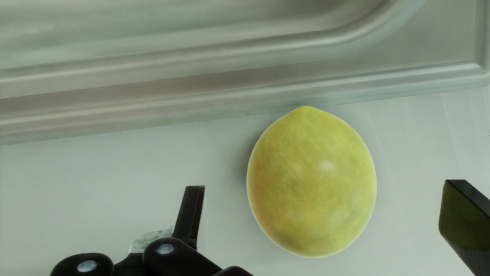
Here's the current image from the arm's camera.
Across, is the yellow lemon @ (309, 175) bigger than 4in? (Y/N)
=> N.
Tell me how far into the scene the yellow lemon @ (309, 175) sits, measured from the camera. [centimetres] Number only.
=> 17.0
